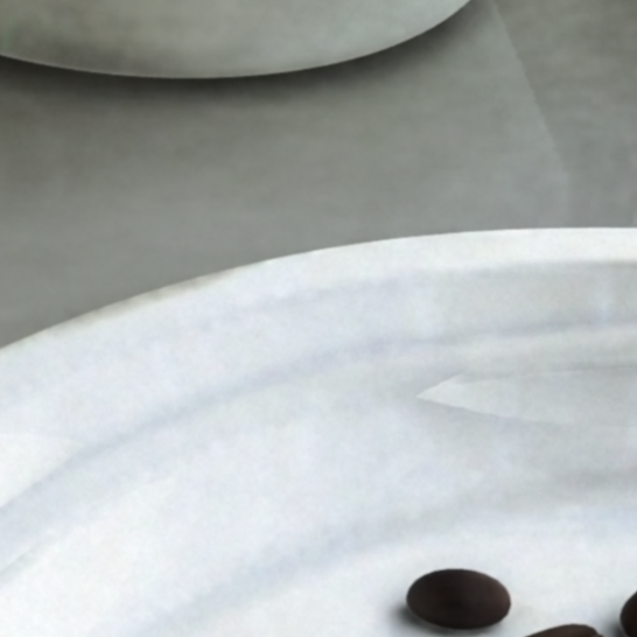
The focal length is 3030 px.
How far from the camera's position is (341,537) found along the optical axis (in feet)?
1.03

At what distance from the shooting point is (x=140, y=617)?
300 millimetres

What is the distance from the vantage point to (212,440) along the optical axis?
308 mm

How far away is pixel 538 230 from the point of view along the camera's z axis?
338 mm

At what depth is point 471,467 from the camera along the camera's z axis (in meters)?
0.32

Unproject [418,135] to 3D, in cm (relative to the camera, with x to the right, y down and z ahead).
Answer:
(1.3, -2.4, 40.6)

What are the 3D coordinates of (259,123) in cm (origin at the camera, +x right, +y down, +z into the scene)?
(-0.8, -2.6, 40.7)

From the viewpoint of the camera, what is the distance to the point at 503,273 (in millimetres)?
329

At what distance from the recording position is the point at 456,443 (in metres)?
0.32

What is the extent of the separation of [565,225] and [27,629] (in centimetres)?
12.2

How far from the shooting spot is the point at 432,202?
0.39 meters

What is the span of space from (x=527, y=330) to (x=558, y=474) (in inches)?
0.64

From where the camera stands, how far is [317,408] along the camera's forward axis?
315 millimetres

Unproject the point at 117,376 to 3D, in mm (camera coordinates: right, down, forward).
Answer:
(-20, 6, 308)
